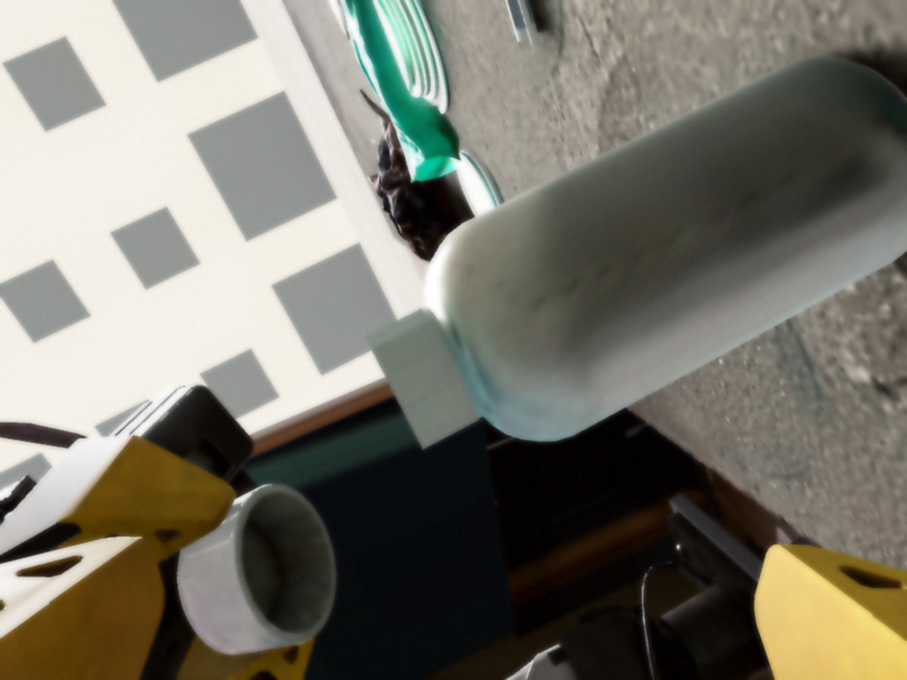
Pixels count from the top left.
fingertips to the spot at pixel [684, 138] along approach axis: 12.5 cm
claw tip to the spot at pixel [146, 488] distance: 12.3 cm
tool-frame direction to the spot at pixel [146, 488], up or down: Down
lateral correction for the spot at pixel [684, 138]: Right
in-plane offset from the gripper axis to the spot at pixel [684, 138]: Right 6.5 cm and up 4.0 cm
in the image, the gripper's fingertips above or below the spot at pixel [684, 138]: Below
